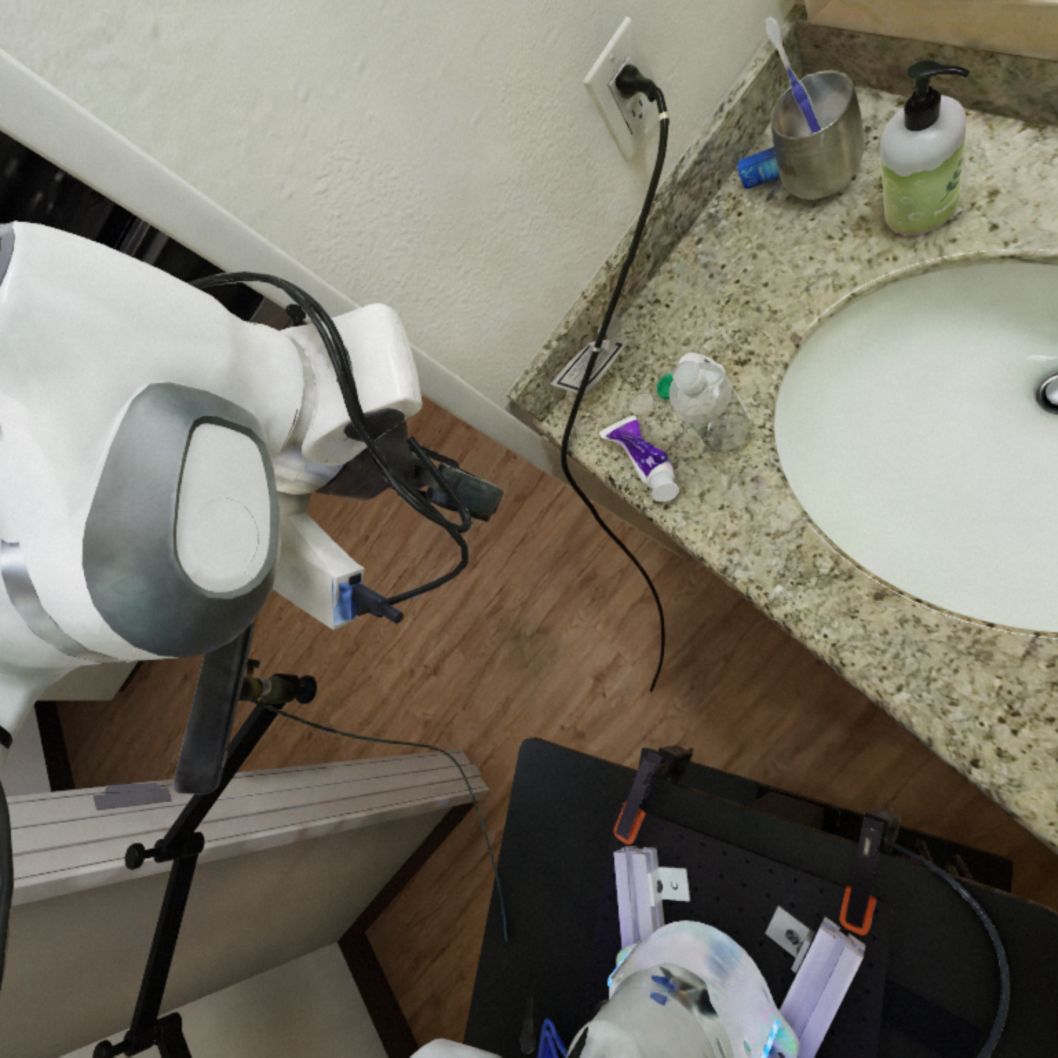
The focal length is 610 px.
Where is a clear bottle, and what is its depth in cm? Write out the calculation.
Position in the image: (710, 413)
Edge pixels: (689, 426), (736, 392)
Size in the image = √((736 - 689)² + (426 - 392)²) = 58 px
True size ≈ 5.7 cm
Distance from the camera = focal length × true size / size in the image = 610 × 5.7 / 58 = 59.9 cm
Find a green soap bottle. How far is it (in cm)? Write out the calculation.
Position in the image: (929, 183)
Edge pixels: (881, 161), (962, 168)
Size in the image = √((962 - 881)² + (168 - 161)²) = 81 px
True size ≈ 7.7 cm
Distance from the camera = focal length × true size / size in the image = 610 × 7.7 / 81 = 58.0 cm
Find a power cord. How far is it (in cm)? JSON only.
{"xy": [630, 75], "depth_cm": 61.4}
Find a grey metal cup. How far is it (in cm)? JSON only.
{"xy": [838, 149], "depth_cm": 64.3}
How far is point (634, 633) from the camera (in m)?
1.586
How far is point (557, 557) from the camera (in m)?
1.765
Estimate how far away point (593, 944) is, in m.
0.766
